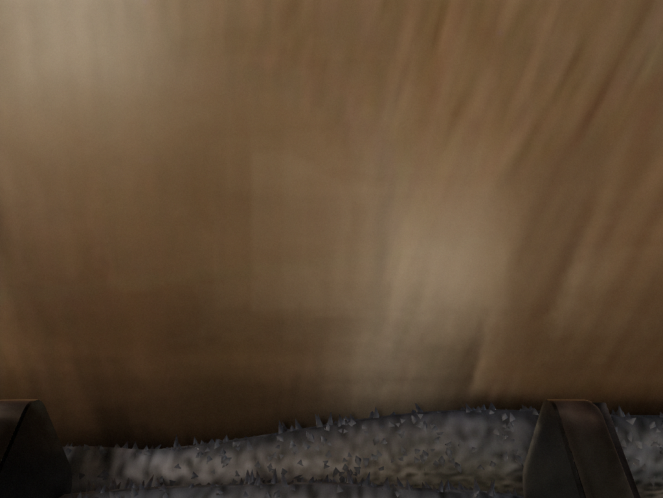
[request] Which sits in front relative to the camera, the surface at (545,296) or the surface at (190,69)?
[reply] The surface at (190,69).
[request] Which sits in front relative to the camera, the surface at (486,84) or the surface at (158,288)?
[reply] The surface at (486,84).
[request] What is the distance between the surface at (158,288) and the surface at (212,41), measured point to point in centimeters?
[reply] Around 3.8 centimeters.
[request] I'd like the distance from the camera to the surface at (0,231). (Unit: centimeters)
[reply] Around 8.8 centimeters.
